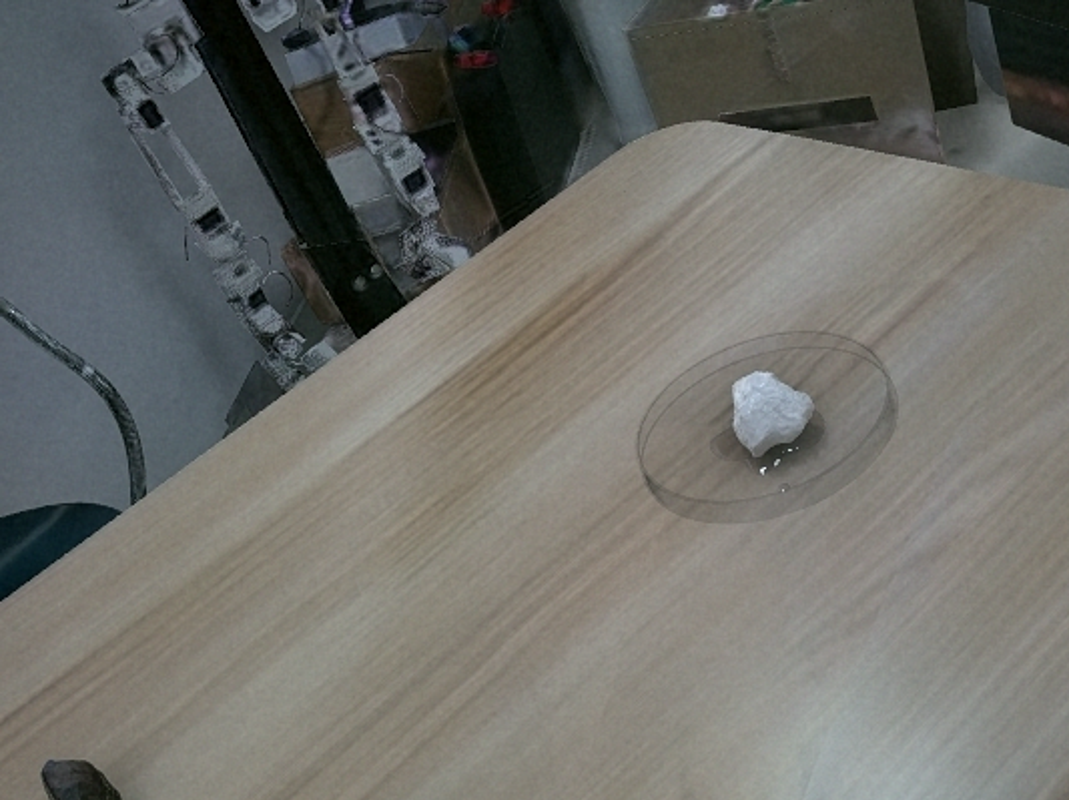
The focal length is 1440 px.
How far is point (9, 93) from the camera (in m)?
1.76
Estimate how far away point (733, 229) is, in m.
0.62
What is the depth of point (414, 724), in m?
0.45
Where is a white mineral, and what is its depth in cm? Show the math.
Location: (773, 404)
Edge pixels: (738, 437), (788, 387)
Span in pixels = √((788 − 738)² + (437 − 387)²) = 71 px
Real span ≈ 2.4 cm
Distance = focal length × real span ÷ span in pixels = 1440 × 2.4 ÷ 71 = 48.7 cm
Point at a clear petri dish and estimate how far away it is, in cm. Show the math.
Location: (674, 438)
Edge pixels: (639, 469), (894, 384)
Span in pixels = √((894 − 639)² + (469 − 384)²) = 269 px
Real span ≈ 9.4 cm
Distance = focal length × real span ÷ span in pixels = 1440 × 9.4 ÷ 269 = 50.3 cm
